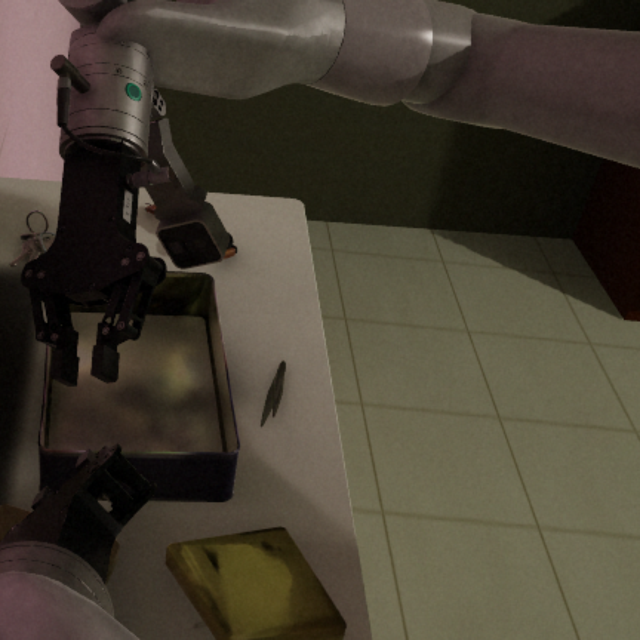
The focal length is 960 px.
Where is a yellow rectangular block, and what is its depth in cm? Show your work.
Pixel: (268, 605)
Endpoints: (177, 582), (321, 582)
Apparent span = 321 - 177 = 144 px
Physical span ~ 9.1 cm
Distance from the camera = focal length * physical span / apparent span = 960 * 9.1 / 144 = 60.7 cm
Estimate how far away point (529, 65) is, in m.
0.729
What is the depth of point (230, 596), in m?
0.587
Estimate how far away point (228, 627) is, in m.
0.569
